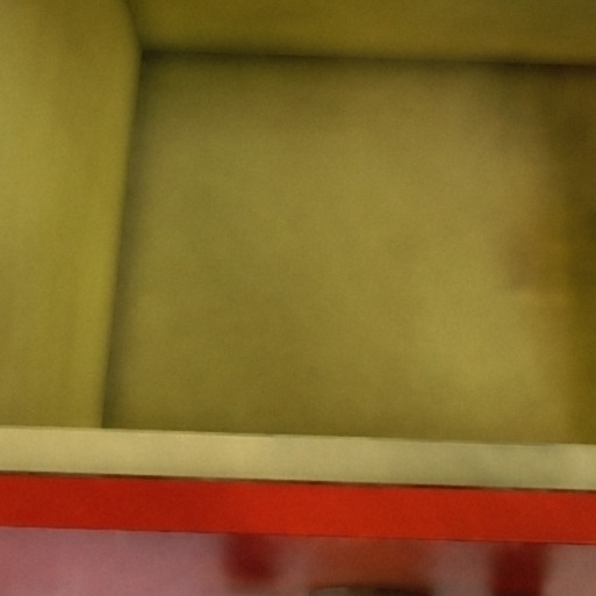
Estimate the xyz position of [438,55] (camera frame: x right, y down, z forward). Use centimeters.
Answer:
(2.9, -4.9, 25.0)

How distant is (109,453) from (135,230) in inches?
4.30

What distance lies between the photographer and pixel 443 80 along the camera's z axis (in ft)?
0.819

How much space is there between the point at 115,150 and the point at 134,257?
0.81 inches

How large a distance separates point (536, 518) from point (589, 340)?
103 mm

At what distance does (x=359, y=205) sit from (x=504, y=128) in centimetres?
3.4

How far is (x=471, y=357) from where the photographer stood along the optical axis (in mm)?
227

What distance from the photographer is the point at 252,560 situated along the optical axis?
0.483 feet

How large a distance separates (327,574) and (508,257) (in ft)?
0.321

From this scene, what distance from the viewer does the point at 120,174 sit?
0.238 m

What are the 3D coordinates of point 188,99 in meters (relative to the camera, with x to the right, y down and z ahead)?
(-0.022, -0.040, 0.251)

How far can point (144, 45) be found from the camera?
0.255 m

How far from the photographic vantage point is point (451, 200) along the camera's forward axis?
24.0 cm

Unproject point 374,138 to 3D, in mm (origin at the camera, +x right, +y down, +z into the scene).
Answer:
(15, -32, 246)

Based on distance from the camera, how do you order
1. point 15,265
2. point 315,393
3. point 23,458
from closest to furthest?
1. point 23,458
2. point 15,265
3. point 315,393

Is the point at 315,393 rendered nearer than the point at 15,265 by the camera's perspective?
No

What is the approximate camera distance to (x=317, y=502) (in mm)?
131

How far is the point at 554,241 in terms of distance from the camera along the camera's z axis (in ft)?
0.771

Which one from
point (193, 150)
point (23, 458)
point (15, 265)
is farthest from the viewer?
point (193, 150)

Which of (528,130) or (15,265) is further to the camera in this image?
(528,130)

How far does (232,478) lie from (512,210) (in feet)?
0.396

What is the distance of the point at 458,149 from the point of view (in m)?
0.244

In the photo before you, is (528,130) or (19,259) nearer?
(19,259)
